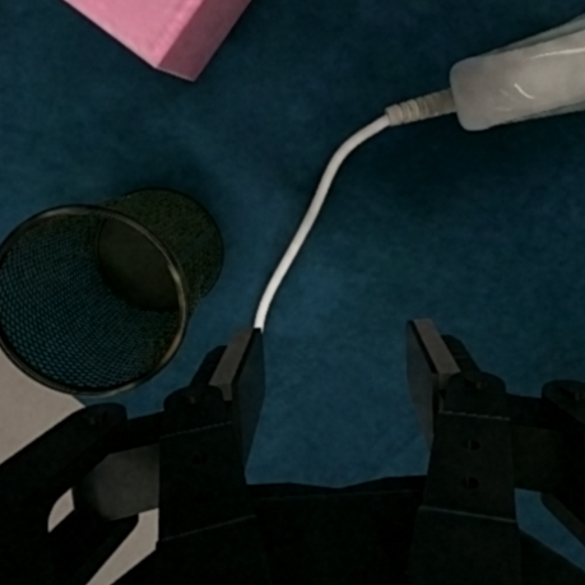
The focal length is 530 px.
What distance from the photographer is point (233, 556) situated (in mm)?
65

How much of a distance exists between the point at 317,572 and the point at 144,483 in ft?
0.170

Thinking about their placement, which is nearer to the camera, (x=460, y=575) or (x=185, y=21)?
(x=460, y=575)

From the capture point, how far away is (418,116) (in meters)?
0.256

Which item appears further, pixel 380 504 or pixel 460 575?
pixel 380 504

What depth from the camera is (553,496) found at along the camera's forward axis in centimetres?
10.8

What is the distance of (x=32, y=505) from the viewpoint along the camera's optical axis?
3.65 inches

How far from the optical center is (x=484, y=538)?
0.063m

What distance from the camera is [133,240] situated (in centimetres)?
32.9

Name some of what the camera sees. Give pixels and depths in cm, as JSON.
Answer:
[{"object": "black mesh pen holder", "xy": [149, 246], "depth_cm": 33.0}]

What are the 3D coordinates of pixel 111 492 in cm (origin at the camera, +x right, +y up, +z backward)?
(-3.4, -3.7, -11.2)

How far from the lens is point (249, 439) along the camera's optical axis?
0.137 m

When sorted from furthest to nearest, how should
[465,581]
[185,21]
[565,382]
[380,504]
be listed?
[185,21], [565,382], [380,504], [465,581]

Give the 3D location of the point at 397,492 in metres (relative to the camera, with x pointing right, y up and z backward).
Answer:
(0.017, -0.030, -0.085)

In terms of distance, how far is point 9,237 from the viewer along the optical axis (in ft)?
0.759

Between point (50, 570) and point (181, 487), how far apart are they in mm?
33

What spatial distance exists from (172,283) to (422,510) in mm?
284

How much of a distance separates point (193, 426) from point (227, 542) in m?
0.041
